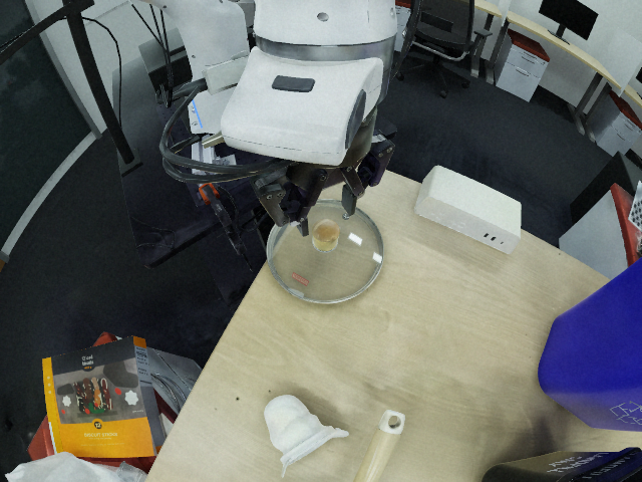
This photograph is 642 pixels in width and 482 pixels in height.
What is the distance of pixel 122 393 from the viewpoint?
407 millimetres

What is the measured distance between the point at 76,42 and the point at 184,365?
0.97 meters

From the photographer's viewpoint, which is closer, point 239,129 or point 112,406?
point 239,129

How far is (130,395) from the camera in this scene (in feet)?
1.34

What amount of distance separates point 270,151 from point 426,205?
33.8 centimetres

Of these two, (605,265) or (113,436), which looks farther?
(605,265)

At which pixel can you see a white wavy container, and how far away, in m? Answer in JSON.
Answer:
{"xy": [296, 425], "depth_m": 0.244}

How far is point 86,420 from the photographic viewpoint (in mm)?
366

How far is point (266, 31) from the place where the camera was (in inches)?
4.55

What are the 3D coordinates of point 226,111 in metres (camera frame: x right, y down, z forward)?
(-0.047, -0.064, 0.122)

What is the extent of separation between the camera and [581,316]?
0.860ft

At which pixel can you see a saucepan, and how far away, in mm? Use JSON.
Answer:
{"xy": [383, 441], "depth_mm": 211}

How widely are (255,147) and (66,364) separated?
0.73 metres

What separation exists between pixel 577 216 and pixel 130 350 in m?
2.25

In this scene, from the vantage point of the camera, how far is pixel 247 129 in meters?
0.12

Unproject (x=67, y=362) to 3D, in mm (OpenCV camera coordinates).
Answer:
(-604, 288, 426)

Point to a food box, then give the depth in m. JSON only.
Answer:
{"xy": [101, 395], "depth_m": 0.400}

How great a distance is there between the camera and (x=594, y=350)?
198 millimetres

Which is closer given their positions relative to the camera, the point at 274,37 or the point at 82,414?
the point at 274,37

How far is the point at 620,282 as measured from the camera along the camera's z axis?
20.2cm

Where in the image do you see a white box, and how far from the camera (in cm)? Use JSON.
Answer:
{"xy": [495, 211], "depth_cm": 37.7}
